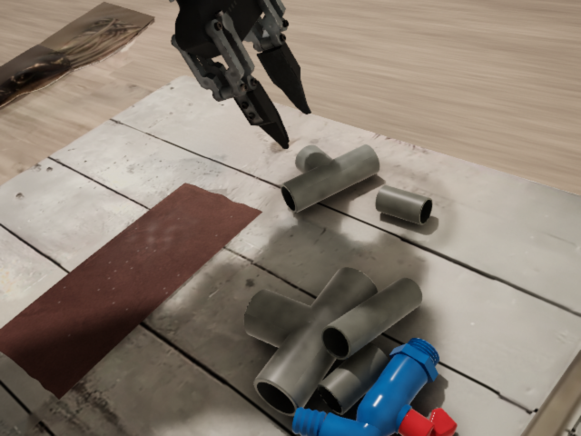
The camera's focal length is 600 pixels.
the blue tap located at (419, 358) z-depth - 13.4 in
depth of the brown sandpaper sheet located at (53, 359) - 16.6 in
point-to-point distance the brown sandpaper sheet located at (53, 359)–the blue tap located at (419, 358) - 9.9 in
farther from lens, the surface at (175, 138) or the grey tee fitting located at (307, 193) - the surface at (175, 138)
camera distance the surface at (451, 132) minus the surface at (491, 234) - 22.2 in
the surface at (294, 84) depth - 19.0 in
